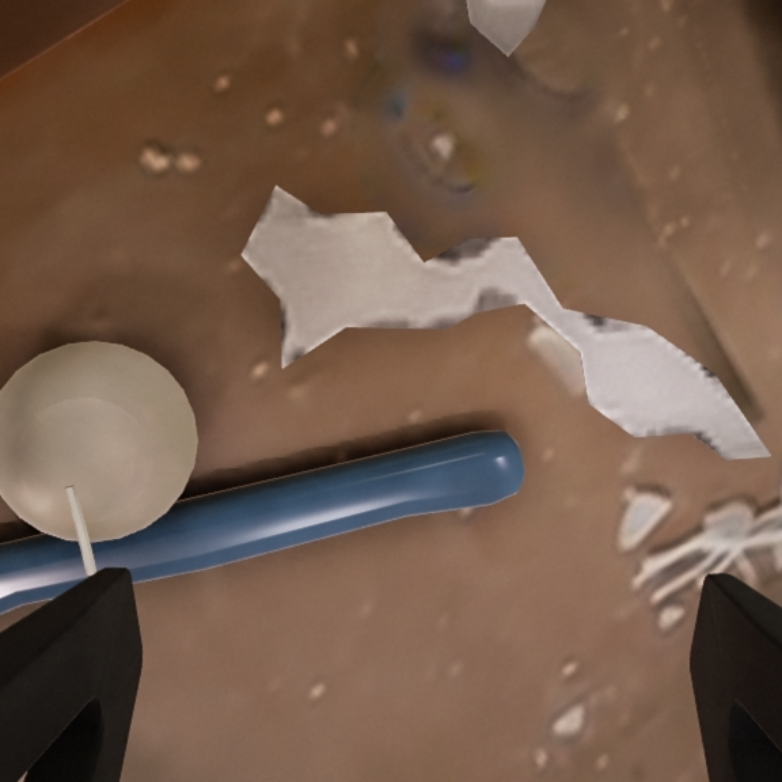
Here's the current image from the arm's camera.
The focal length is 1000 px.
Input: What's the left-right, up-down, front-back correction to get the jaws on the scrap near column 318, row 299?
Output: left: 0.8 inches / up: 0.1 inches / forward: 3.4 inches
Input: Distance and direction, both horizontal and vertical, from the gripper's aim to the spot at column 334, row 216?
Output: left: 0.6 inches / up: 0.7 inches
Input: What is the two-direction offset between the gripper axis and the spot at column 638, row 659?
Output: right: 1.9 inches / down: 3.2 inches
